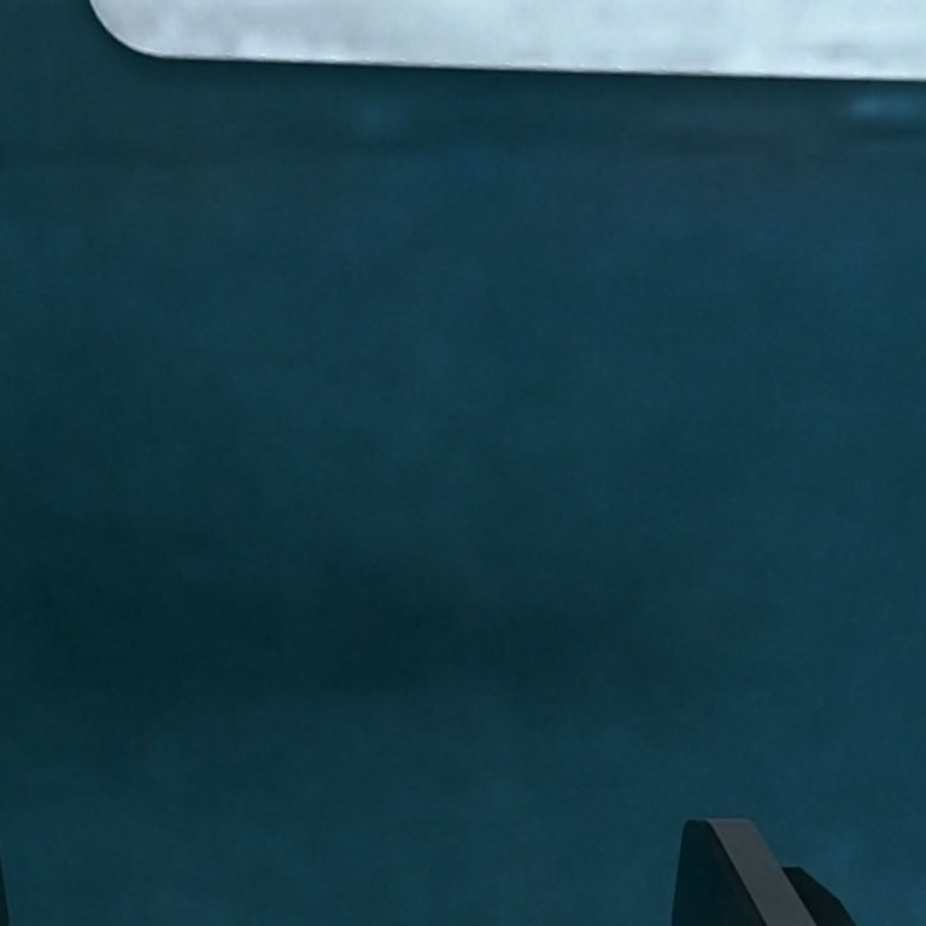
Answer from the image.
Along the approach direction, how far is point (x=44, y=778) past the fingertips? Answer in a sentence.

The along-axis distance from the fingertips to point (x=44, y=778) works out to 5.0cm.

Gripper needs to go left or right to reach point (x=44, y=778)? Answer in a sentence.

For alignment with point (x=44, y=778), the direction of travel is left.

